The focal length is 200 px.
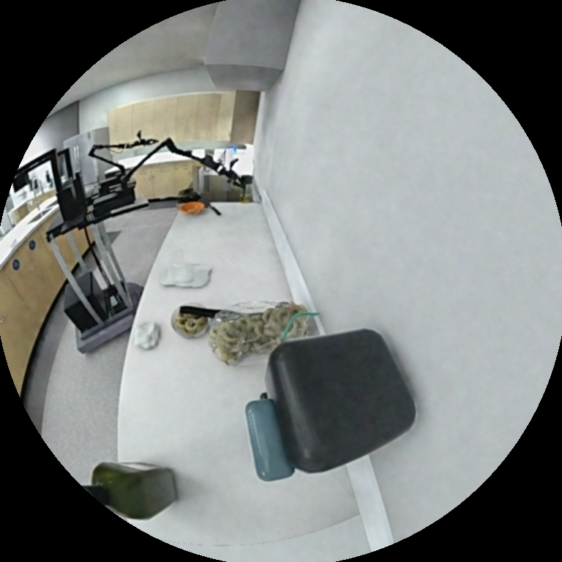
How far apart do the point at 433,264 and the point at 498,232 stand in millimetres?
102

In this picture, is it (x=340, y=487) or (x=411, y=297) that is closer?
(x=411, y=297)

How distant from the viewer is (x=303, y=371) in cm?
20.4

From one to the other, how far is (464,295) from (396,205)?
0.170 meters

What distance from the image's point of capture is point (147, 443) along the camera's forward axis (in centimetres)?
28.6

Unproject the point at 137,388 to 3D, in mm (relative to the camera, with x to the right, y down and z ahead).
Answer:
(-395, 296, 386)

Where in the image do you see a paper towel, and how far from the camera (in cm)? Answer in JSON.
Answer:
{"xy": [192, 275], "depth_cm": 70.7}

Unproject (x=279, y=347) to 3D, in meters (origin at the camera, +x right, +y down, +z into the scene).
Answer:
(-0.001, 0.083, 0.236)

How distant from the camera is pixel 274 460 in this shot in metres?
0.154

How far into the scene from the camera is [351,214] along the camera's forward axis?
379mm

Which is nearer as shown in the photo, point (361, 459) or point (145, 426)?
point (361, 459)

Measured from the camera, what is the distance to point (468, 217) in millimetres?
142

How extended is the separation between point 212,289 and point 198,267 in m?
0.123

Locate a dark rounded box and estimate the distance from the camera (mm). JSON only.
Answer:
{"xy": [296, 425], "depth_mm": 163}

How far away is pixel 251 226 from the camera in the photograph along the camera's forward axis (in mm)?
1093

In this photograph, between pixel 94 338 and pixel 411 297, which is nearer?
pixel 411 297

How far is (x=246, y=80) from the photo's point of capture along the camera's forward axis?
964 millimetres

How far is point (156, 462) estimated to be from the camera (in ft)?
0.848

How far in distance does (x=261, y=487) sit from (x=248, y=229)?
1.108 metres
